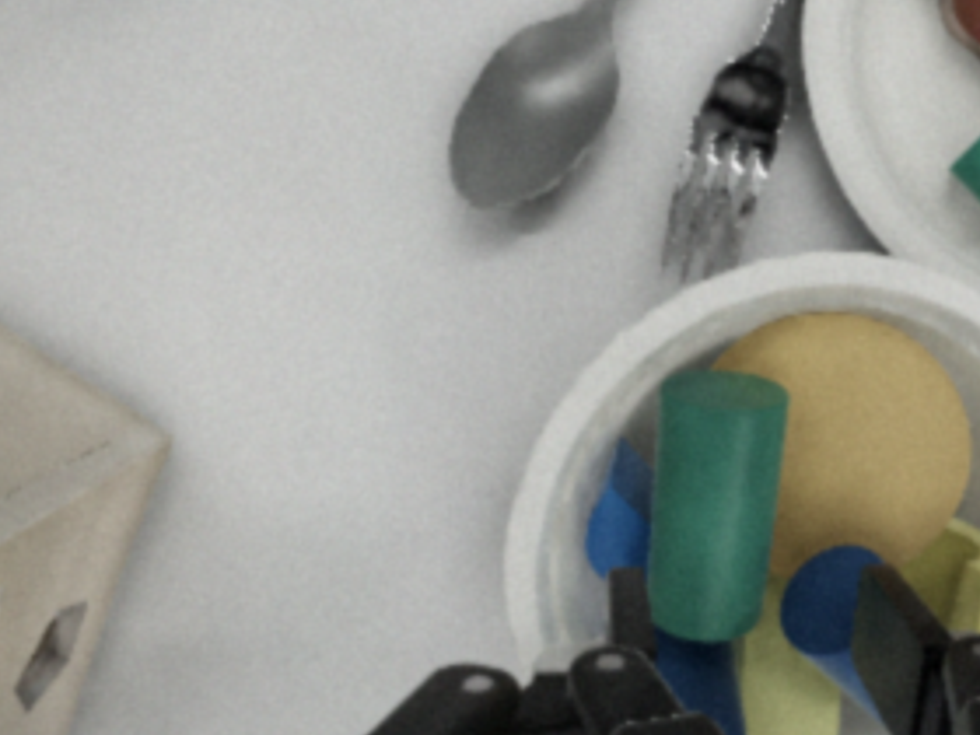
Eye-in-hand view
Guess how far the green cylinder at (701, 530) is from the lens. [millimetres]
195 mm
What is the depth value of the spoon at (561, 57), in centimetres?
22.3 cm
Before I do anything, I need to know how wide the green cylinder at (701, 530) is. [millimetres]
29 mm
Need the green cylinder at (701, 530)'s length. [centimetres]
6.5 cm
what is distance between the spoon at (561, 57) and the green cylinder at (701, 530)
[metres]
0.134 m
